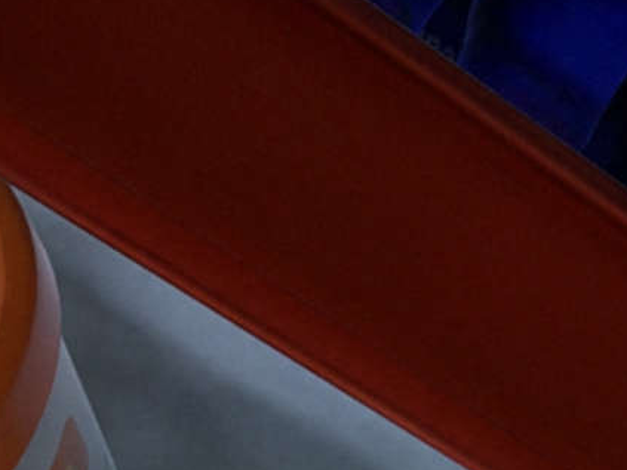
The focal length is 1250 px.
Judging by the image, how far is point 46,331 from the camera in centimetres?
14.8

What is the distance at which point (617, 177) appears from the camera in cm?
42.2

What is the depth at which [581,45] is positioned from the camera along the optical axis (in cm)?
31.7

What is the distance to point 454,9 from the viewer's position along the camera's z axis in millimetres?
407
